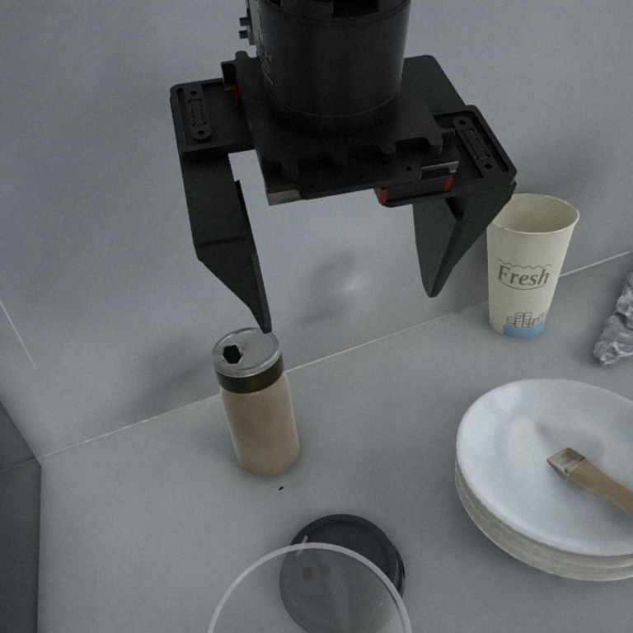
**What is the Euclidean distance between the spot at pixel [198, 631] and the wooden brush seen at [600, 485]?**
0.298 meters.

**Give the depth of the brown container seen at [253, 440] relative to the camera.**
0.458 meters.

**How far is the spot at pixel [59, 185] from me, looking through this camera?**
0.412 meters.

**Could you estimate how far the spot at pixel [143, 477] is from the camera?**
0.501 meters.

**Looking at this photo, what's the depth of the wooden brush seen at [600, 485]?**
0.392 meters.

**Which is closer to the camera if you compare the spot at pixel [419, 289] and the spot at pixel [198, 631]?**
The spot at pixel [198, 631].

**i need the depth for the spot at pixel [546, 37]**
0.503 meters.

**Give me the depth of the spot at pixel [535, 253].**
0.527 meters.

